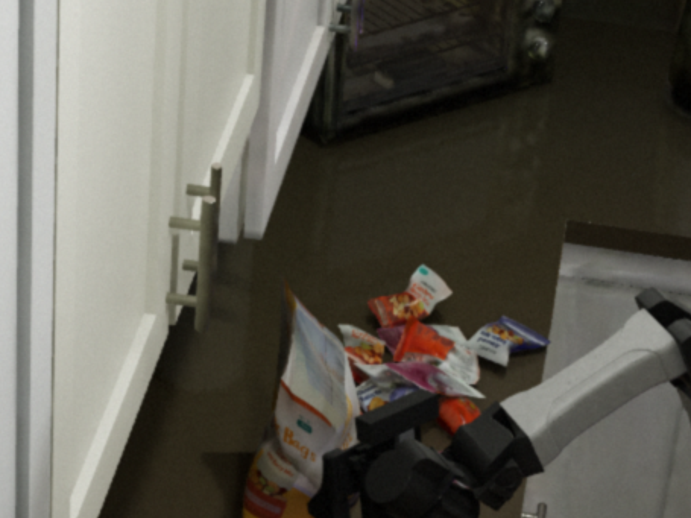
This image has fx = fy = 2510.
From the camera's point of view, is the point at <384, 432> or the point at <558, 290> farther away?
The point at <558, 290> is further.
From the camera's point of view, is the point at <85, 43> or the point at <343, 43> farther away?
The point at <343, 43> is further.
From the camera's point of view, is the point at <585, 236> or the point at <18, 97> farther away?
The point at <585, 236> is further.
